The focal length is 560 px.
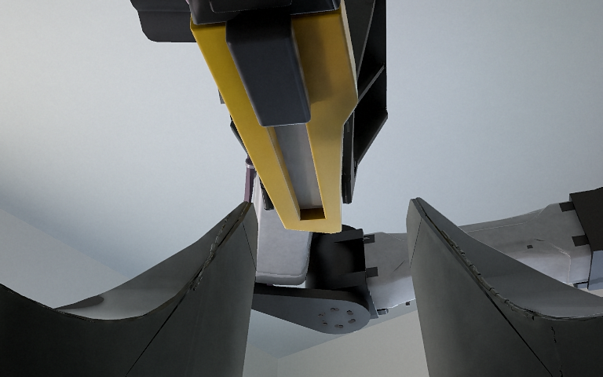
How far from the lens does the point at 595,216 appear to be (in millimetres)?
490

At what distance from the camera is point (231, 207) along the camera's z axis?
81.00 inches

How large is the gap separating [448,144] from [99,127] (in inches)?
44.00

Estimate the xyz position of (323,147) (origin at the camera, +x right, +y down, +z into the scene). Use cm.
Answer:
(0.6, -1.1, 15.5)

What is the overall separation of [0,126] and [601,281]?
1773mm

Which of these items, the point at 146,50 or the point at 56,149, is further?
the point at 56,149

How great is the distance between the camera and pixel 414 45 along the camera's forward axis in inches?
60.56

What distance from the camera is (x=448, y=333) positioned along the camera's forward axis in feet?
0.360

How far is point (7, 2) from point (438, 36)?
3.720ft

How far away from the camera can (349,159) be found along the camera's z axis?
193 mm

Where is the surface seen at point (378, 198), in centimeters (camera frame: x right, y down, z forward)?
(27.9, 3.5, 201.8)

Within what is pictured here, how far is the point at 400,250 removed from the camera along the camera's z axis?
1.734 feet

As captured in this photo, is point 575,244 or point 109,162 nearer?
point 575,244

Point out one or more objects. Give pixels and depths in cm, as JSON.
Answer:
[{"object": "yellow utility knife", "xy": [297, 111], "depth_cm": 12.6}]

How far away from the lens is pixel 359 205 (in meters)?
2.048

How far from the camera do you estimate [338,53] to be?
11.5 cm

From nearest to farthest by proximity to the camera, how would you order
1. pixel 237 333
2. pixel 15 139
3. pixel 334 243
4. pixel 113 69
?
1. pixel 237 333
2. pixel 334 243
3. pixel 113 69
4. pixel 15 139

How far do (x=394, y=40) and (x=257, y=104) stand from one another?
148.0cm
